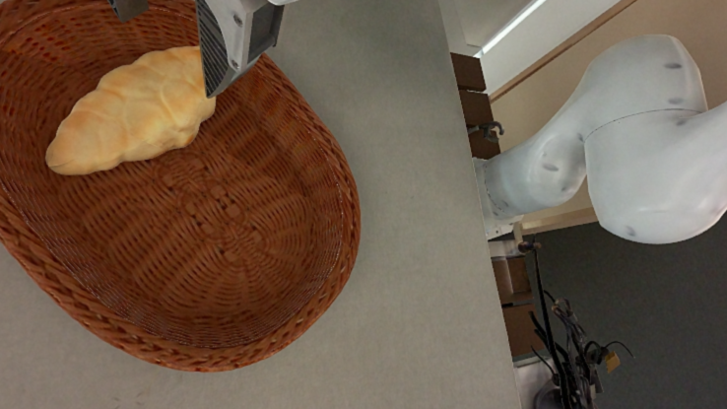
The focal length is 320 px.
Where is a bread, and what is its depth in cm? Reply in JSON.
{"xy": [109, 118], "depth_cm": 27.2}
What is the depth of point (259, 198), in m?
0.33
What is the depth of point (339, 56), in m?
0.42
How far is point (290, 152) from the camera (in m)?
0.35
